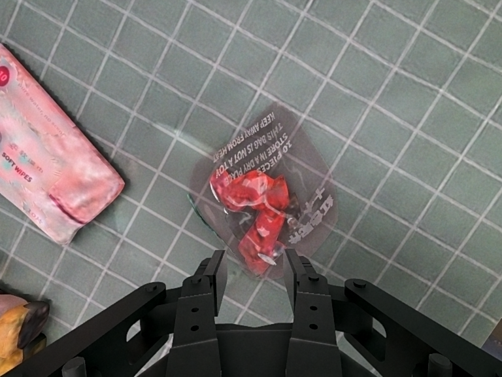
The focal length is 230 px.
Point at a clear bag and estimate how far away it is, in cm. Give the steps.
Location: (279, 167)
Edges: (228, 142), (313, 253)
Size in the image = sqrt((313 - 228)^2 + (253 - 142)^2) = 140 px
Actual size: about 13.4 cm
Depth = focal length * actual size / size in the image = 230 * 13.4 / 140 = 22.0 cm
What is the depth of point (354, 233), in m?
0.226
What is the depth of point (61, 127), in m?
0.213
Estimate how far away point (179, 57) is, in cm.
21.9
